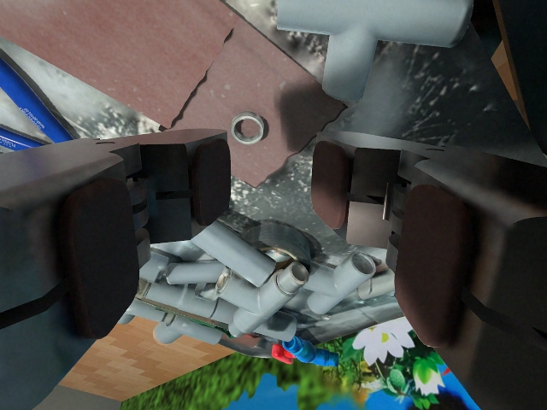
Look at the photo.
Please tell me the depth of the grey tee pipe fitting seen at 249,316 as seen from the camera.
A. 67.2 centimeters
B. 30.7 centimeters
B. 30.7 centimeters
What distance is the blue plastic water tap seen at 282,352 from the camera at?
A. 43.3 centimeters
B. 125.6 centimeters
C. 73.8 centimeters
A. 43.3 centimeters
how much deeper in the frame is the blue handled side cutters seen at 52,125 than pixel 315,205
A. 12.8 centimeters
B. 8.0 centimeters
B. 8.0 centimeters
If I'm looking through this camera, how far away is pixel 436,169?
A. 13.8 centimeters
B. 6.9 centimeters
B. 6.9 centimeters
Am I right that pixel 199,243 is closer to the camera than pixel 103,284, or not?
A. Yes
B. No
B. No
Which object has the greater depth, pixel 351,20 or pixel 55,9?
A. pixel 351,20
B. pixel 55,9
B. pixel 55,9
Distance of pixel 183,305 from the lens?
A. 46.6 centimeters
B. 65.3 centimeters
C. 23.7 centimeters
D. 33.2 centimeters
D. 33.2 centimeters
If I drew a straight line from the blue handled side cutters seen at 52,125 to the grey tee pipe fitting seen at 249,316, how long would it be?
A. 21.6 centimeters
B. 33.5 centimeters
C. 51.8 centimeters
A. 21.6 centimeters
